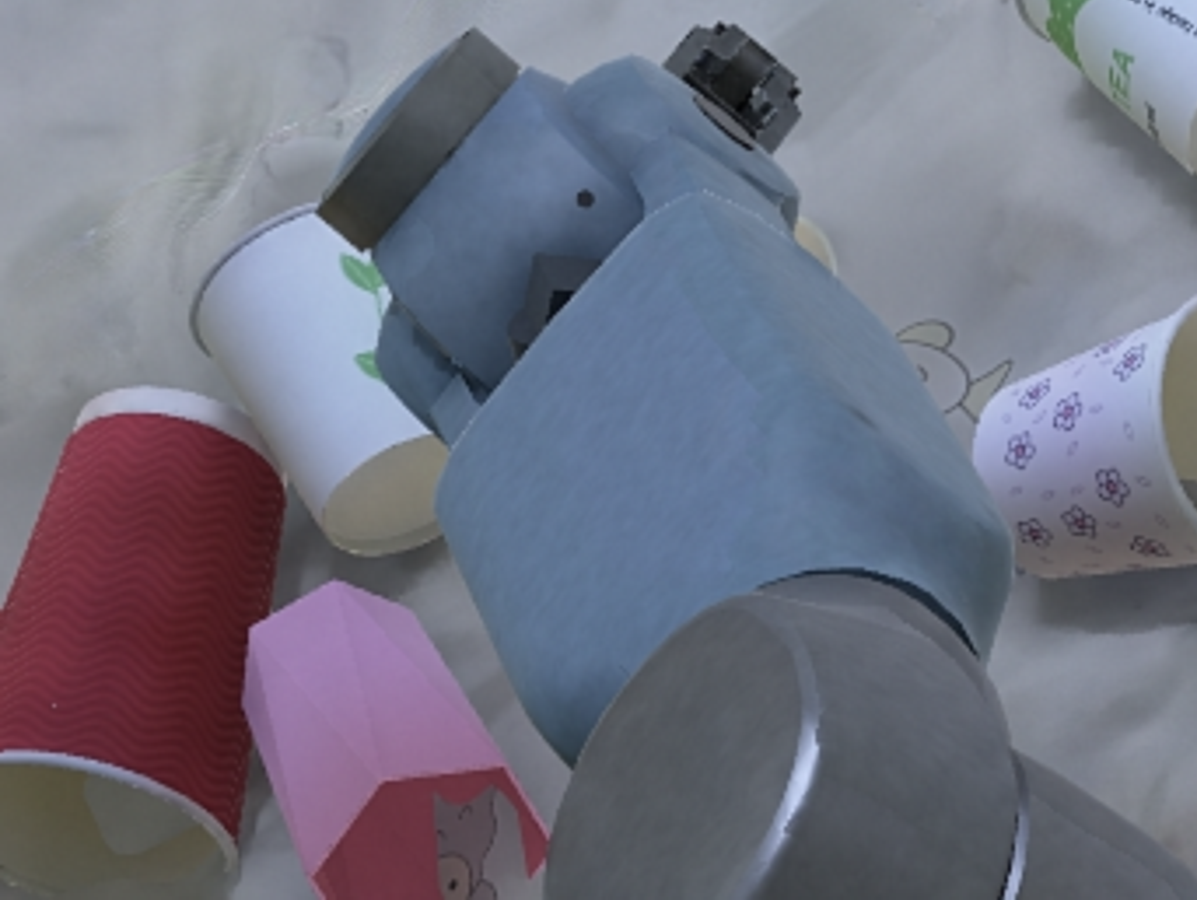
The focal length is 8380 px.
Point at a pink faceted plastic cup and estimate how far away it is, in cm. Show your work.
Pixel: (313, 667)
Edge pixels: (285, 606), (437, 871)
Span in pixels = sqrt((437 - 285)^2 + (871 - 606)^2) = 305 px
True span ≈ 8.5 cm
Depth = focal length * true span / span in pixels = 8380 * 8.5 / 305 = 233.5 cm
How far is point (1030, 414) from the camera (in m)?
2.200
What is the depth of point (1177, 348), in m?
2.222
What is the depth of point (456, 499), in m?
1.845
